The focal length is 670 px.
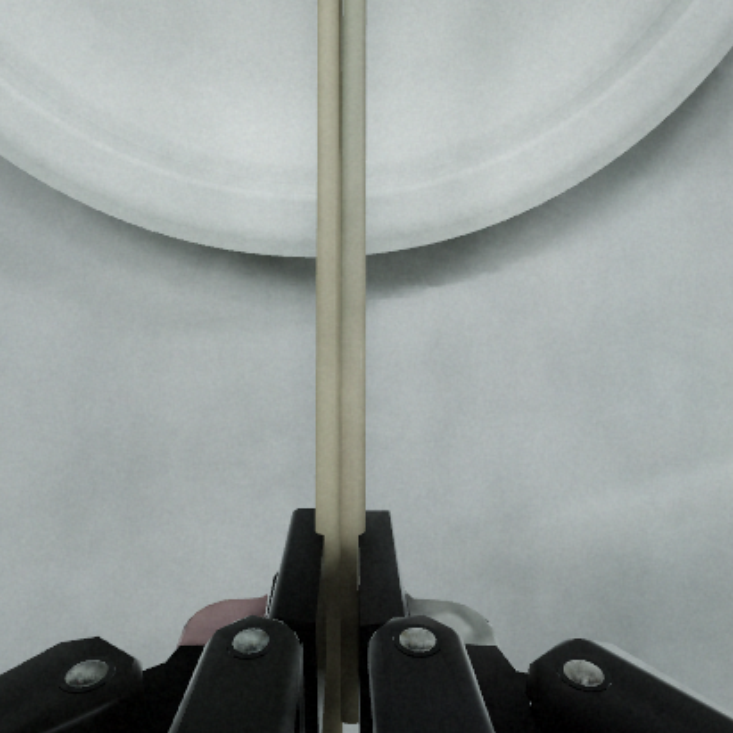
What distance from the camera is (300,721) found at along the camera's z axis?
0.086m

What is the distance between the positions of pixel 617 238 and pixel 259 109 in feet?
0.317

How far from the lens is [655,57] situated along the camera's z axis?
0.466 ft

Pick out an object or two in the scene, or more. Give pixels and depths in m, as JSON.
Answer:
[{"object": "wooden stirrer", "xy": [325, 173], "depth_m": 0.111}]

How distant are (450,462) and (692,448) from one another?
2.67 inches

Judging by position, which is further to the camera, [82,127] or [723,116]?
[723,116]

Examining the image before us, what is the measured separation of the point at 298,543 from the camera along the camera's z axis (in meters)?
0.113

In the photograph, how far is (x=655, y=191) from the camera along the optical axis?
0.564 feet

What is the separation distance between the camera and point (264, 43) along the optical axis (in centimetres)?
15.4

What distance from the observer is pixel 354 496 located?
116mm

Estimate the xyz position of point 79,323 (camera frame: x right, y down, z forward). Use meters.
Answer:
(-0.074, -0.011, 0.171)

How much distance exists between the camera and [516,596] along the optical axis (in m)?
0.199

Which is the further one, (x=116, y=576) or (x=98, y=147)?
(x=116, y=576)

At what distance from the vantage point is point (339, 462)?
116 millimetres

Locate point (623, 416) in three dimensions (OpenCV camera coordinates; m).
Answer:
(0.070, 0.013, 0.187)

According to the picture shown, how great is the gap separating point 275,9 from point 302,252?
0.059 metres
